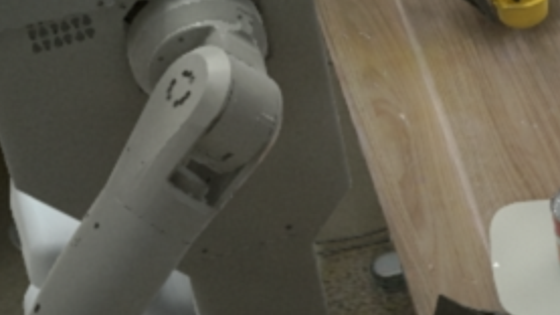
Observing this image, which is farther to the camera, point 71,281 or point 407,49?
point 407,49

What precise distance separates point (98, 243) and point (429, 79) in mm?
930

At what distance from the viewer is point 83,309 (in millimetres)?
3580

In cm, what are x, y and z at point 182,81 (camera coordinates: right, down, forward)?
(-10.6, -8.2, 358.3)

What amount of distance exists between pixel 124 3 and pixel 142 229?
26.0cm

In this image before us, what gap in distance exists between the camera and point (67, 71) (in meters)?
3.693

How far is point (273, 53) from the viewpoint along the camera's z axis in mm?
3744

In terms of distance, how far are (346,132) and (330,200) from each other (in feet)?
5.523

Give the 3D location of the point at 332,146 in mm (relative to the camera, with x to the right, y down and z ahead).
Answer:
(62, -13, 3864)

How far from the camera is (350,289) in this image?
5345mm

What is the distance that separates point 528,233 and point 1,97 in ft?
2.608

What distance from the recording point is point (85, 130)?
3.759 metres

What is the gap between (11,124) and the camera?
12.227ft

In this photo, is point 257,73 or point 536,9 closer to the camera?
point 257,73

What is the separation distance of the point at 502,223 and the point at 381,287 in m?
1.190

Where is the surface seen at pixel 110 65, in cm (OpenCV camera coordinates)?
(-19.1, -10.3, 370.1)

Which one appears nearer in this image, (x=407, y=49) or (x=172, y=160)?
(x=172, y=160)

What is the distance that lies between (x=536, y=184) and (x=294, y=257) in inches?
16.20

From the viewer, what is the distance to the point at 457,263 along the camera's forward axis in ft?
13.626

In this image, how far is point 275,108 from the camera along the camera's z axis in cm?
359.3

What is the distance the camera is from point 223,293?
3.990 m
